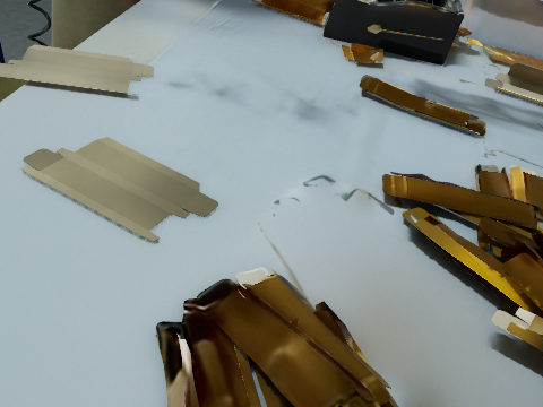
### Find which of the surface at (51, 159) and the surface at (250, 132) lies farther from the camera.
surface at (250, 132)

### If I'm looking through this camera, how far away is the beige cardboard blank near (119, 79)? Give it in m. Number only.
0.641

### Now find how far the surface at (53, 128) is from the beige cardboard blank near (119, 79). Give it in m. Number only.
0.107

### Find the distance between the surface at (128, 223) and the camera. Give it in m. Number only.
0.476

